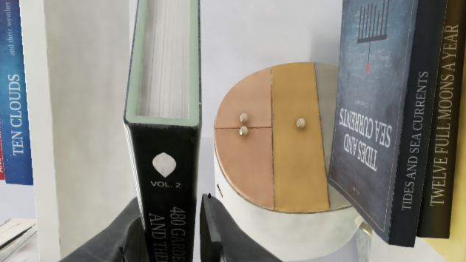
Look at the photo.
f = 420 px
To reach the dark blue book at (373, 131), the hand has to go right.
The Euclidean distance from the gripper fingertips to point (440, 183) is 21 cm.
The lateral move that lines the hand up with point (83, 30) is 8 cm to the left.
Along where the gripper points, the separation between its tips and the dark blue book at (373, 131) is 13 cm.
